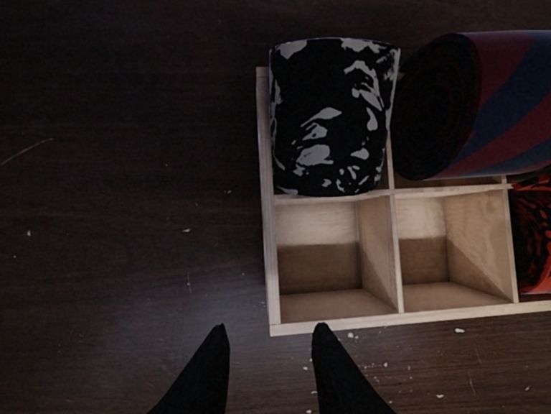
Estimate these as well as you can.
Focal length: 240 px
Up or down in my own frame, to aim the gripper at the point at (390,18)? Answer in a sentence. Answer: In the gripper frame, the vertical direction toward the point at (390,18) is up.
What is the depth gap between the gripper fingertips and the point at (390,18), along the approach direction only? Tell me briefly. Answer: Approx. 7.3 inches.
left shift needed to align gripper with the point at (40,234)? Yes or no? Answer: yes
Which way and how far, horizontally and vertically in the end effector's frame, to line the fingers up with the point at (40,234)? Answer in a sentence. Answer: The gripper should go 7.2 inches left and 0.5 inches down.
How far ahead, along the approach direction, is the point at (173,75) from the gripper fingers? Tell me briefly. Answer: About 6.1 inches.
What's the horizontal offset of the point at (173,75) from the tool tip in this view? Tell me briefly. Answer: 3.0 inches left, roughly.
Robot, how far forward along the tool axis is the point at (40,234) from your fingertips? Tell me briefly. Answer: 4.1 inches or so.
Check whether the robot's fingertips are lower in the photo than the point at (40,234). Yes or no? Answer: Yes.
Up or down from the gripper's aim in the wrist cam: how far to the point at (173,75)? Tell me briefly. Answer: Approximately 4.0 inches up.
